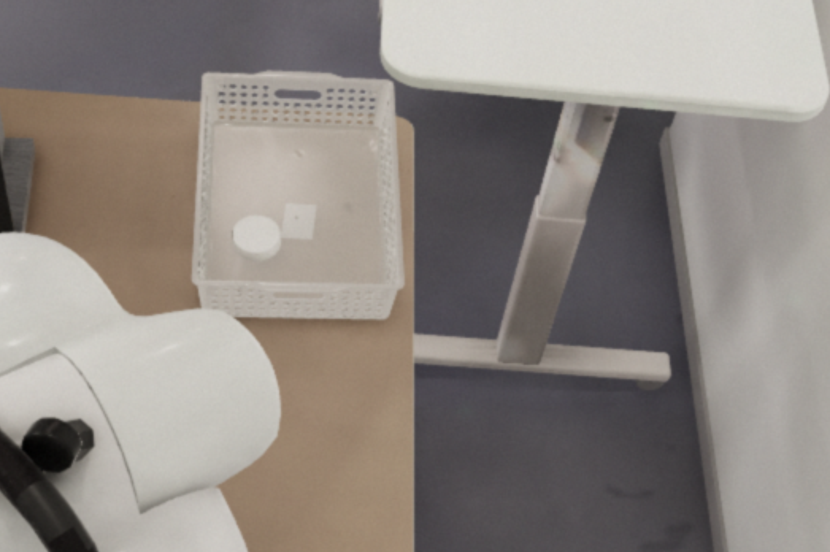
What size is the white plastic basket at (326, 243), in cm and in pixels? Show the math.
Real size ≈ 21.3 cm
Edge pixels: (195, 195), (399, 195)
Size in the image = 399 − 195 = 204 px
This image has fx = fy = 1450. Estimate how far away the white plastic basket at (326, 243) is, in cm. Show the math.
Depth = focal length × real size / size in the image = 1450 × 21.3 / 204 = 151.4 cm
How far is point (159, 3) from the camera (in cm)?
301.3
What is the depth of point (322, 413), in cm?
145.0
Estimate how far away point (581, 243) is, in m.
2.775
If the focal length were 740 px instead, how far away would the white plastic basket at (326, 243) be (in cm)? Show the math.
Depth = focal length × real size / size in the image = 740 × 21.3 / 204 = 77.3 cm
